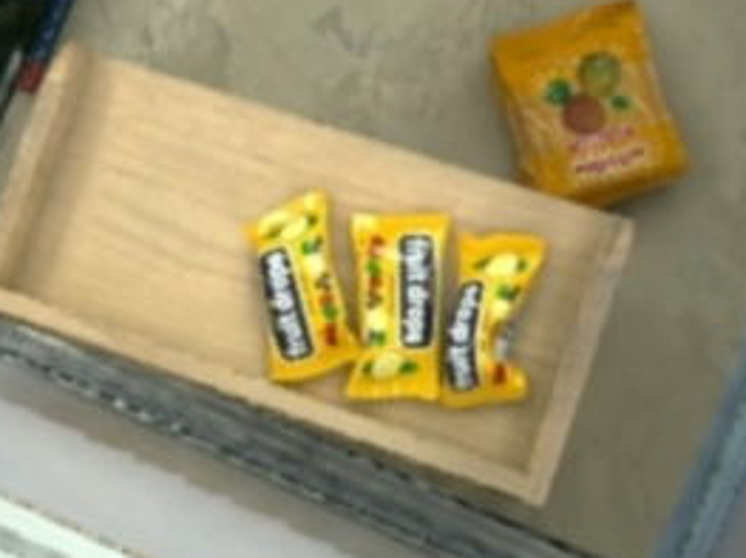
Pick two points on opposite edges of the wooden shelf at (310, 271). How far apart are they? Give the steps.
True size ≈ 39.6 cm
Edges: (11, 172), (589, 365)
Size in the image = √((589 − 11)² + (365 − 172)²) = 609 px
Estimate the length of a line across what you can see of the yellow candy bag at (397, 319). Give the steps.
True size ≈ 11.9 cm
Edges: (395, 396), (401, 218)
Size in the image = √((401 − 395)² + (396 − 218)²) = 178 px
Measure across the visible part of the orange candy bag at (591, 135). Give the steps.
True size ≈ 17.0 cm
Edges: (556, 19), (612, 200)
Size in the image = √((612 − 556)² + (200 − 19)²) = 189 px
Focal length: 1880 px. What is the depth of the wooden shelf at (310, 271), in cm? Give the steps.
Distance = focal length × true size / size in the image = 1880 × 39.6 / 609 = 122.2 cm
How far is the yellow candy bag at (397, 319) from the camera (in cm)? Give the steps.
Distance = focal length × true size / size in the image = 1880 × 11.9 / 178 = 125.7 cm
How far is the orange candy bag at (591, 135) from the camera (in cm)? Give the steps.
Distance = focal length × true size / size in the image = 1880 × 17.0 / 189 = 169.1 cm
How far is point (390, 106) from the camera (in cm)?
170.9
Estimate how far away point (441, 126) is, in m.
1.700
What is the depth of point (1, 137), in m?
1.761
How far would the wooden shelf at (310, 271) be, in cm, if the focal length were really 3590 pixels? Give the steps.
Distance = focal length × true size / size in the image = 3590 × 39.6 / 609 = 233.4 cm
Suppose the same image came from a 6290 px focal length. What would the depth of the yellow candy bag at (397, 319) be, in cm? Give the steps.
Distance = focal length × true size / size in the image = 6290 × 11.9 / 178 = 420.5 cm
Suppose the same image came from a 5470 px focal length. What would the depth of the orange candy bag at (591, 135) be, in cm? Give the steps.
Distance = focal length × true size / size in the image = 5470 × 17.0 / 189 = 492.0 cm
